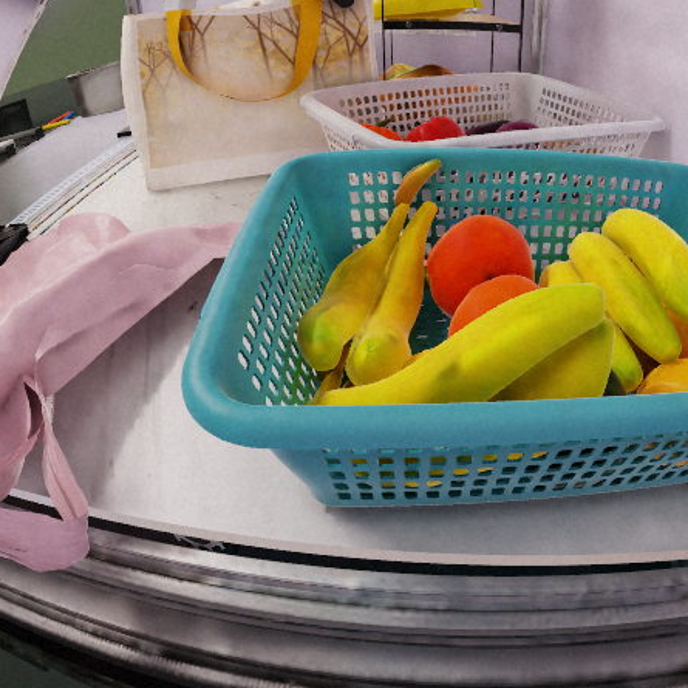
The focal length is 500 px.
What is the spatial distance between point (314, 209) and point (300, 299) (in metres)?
0.09

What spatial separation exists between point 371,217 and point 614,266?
0.909 feet

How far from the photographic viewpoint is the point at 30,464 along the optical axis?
0.918ft

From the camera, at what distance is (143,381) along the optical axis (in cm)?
33.3

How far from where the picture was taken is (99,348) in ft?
1.03

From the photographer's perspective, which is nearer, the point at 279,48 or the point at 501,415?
the point at 501,415

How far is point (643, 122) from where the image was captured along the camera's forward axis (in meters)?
0.41

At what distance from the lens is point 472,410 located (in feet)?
0.49

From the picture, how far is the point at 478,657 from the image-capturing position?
0.705 feet

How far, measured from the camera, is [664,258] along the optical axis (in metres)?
0.23

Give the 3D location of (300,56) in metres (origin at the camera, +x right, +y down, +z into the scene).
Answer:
(-0.053, -0.324, 0.501)

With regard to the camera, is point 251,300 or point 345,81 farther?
point 345,81

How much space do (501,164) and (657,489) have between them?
24.2 cm

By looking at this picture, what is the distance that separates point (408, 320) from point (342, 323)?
73mm

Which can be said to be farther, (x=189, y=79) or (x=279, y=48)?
(x=189, y=79)

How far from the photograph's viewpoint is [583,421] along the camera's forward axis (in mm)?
144

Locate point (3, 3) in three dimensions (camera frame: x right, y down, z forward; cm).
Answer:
(-33.4, -32.5, 32.6)

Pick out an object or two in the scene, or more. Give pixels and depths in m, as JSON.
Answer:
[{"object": "teal plastic basket", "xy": [206, 370], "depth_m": 0.176}, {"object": "pink bag", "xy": [68, 294], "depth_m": 0.294}, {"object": "white plastic basket", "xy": [334, 124], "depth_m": 0.418}]
